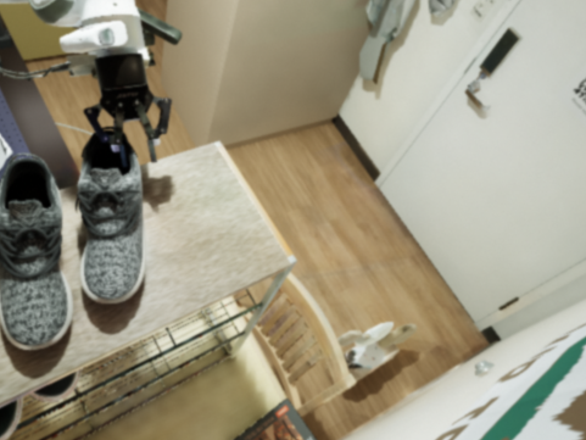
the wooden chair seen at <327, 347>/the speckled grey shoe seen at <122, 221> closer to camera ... speckled grey shoe
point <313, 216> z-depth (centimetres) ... 271
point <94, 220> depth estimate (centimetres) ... 74
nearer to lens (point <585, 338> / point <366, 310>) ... point <585, 338>
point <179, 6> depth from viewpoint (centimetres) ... 235
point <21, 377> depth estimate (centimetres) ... 68
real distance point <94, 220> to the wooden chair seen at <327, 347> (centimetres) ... 88
